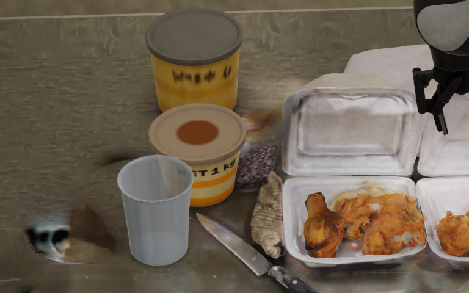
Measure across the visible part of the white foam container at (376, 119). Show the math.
True size ≈ 19.6 cm
Edge pixels: (282, 131), (421, 131)
Size in pixels = 421 − 282 = 139 px
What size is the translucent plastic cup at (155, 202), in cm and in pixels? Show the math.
True size ≈ 15.6 cm
Edge pixels: (155, 155), (155, 265)
Size in pixels = 265 − 155 = 110 px
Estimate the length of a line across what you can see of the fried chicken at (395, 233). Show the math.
True size ≈ 8.6 cm
Edge pixels: (362, 236), (424, 231)
Size in pixels = √((424 − 362)² + (236 − 231)²) = 62 px
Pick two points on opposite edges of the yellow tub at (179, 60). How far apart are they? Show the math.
True size ≈ 13.4 cm
Edge pixels: (151, 60), (238, 58)
Size in pixels = √((238 − 151)² + (60 − 58)²) = 87 px
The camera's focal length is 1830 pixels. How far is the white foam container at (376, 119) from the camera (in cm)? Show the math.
Depth = focal length × true size ÷ size in pixels = 1830 × 19.6 ÷ 139 = 258.0 cm
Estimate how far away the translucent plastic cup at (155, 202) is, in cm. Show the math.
Depth = focal length × true size ÷ size in pixels = 1830 × 15.6 ÷ 110 = 259.5 cm
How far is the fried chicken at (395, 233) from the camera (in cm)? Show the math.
Depth = focal length × true size ÷ size in pixels = 1830 × 8.6 ÷ 62 = 253.8 cm
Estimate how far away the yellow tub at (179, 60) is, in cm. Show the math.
Depth = focal length × true size ÷ size in pixels = 1830 × 13.4 ÷ 87 = 281.9 cm
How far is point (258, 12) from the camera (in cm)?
311.0
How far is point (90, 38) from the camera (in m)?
3.056
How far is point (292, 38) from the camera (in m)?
3.041
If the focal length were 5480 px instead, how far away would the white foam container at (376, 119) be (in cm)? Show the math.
Depth = focal length × true size ÷ size in pixels = 5480 × 19.6 ÷ 139 = 772.7 cm
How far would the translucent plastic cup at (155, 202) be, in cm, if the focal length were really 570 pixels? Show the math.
Depth = focal length × true size ÷ size in pixels = 570 × 15.6 ÷ 110 = 80.8 cm
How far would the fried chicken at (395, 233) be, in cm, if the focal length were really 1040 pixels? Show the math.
Depth = focal length × true size ÷ size in pixels = 1040 × 8.6 ÷ 62 = 144.3 cm
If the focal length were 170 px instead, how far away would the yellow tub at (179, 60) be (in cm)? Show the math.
Depth = focal length × true size ÷ size in pixels = 170 × 13.4 ÷ 87 = 26.2 cm
